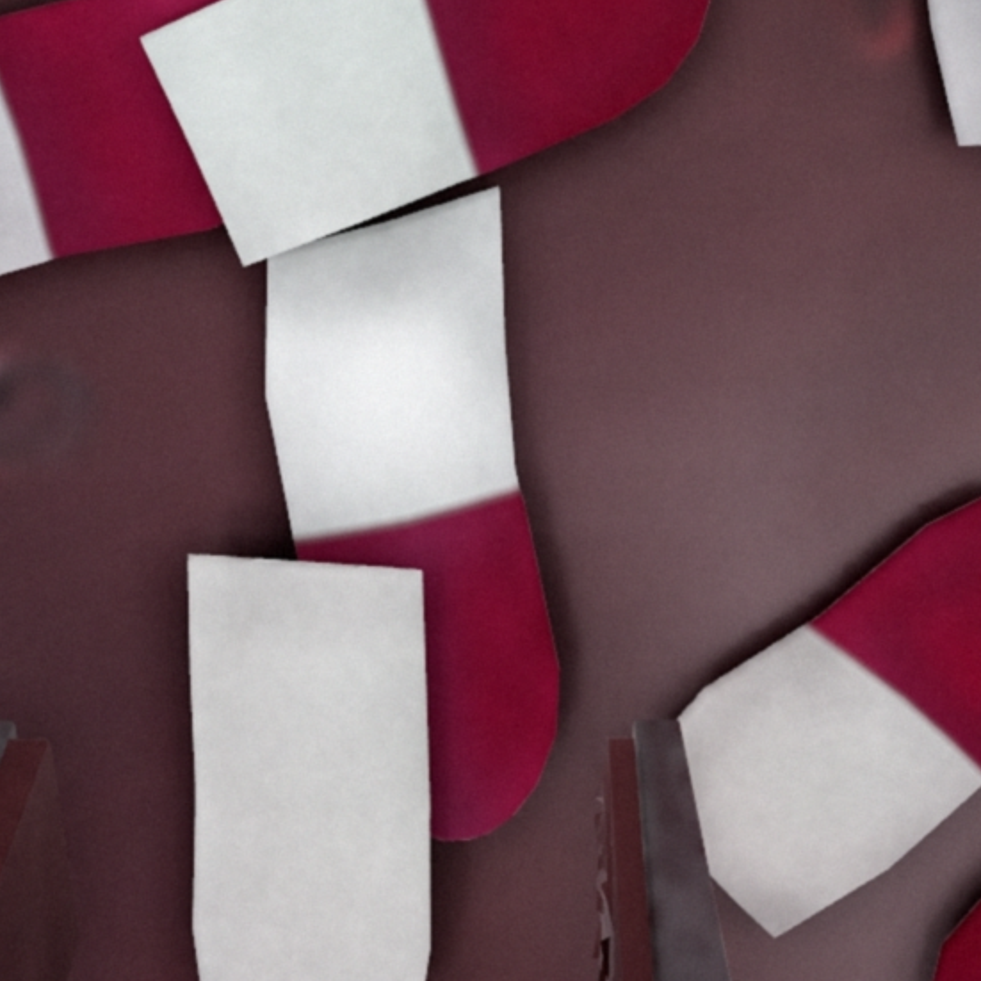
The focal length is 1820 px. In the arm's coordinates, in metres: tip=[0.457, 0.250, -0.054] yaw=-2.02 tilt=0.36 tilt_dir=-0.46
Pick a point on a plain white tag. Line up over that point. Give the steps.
Plain white tag: pixel (289, 962)
Going straight down, the gripper lands at: (360, 730)
Offset right in the image ≈ -0.007 m
Offset up in the image ≈ -0.024 m
Image right, in the arm's axes = (cos(yaw), sin(yaw)) = (cos(-2.02), sin(-2.02)) = (-0.434, -0.901)
Image up, in the arm's axes = (-sin(yaw), cos(yaw)) = (0.901, -0.434)
Move = offset right × image right + offset up × image up = -0.007 × (-0.434, -0.901) + (-0.024) × (0.901, -0.434) = (-0.019, 0.017) m
Goal = tip + move = (0.457, 0.250) + (-0.019, 0.017) = (0.438, 0.267) m
Length of the move = √((-0.019)² + 0.017²) = 0.025 m
Lined up already (within 0.02 m)? 0.025 ≥ 0.02, so no
